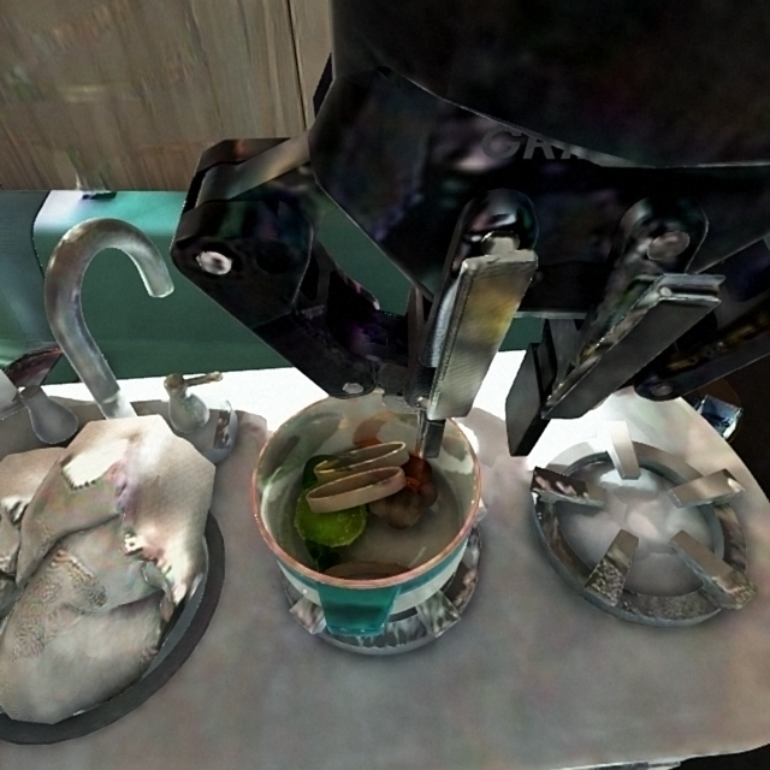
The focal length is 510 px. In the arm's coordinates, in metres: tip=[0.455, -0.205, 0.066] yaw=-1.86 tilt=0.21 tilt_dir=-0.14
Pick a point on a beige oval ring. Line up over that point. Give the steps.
Beige oval ring: pixel (362, 481)
Going straight down, the gripper lands at: (444, 600)
Offset right in the picture ≈ -0.046 m
Offset up in the picture ≈ 0.055 m
Picture right, in the arm's axes = (cos(yaw), sin(yaw)) = (cos(-1.86), sin(-1.86)) = (-0.285, -0.958)
Picture up, in the arm's axes = (-sin(yaw), cos(yaw)) = (0.958, -0.285)
Move = offset right × picture right + offset up × picture up = -0.046 × (-0.285, -0.958) + 0.055 × (0.958, -0.285) = (0.066, 0.028) m
Goal = tip + move = (0.455, -0.205) + (0.066, 0.028) = (0.521, -0.177) m
Distance to move = √(0.066² + 0.028²) = 0.072 m
Lined up to begin with (within 0.02 m)? 0.072 ≥ 0.02, so no
